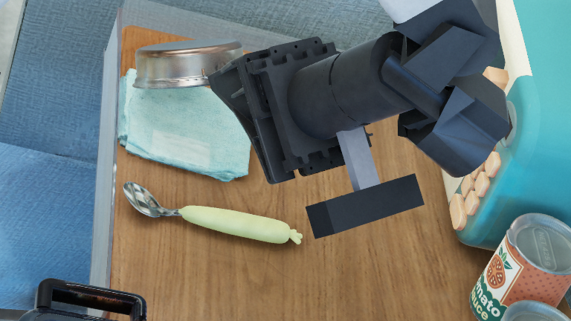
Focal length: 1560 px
Input: What's the camera's distance to the silver metal pot at pixel 172,59?
Output: around 1.3 m
Input: Pick the farther one: the point at 490,0 or the spoon at pixel 263,232.
Output: the spoon at pixel 263,232
Input: What's the camera depth reading for the point at 549,303?
Output: around 1.2 m
Input: Compute the norm of the vector from the point at 490,0 to the point at 267,242.
Output: around 0.3 m
Input: How far would I have to move to get from the point at 436,312 to the silver metal pot at pixel 172,59 in a straight line?
Output: around 0.3 m
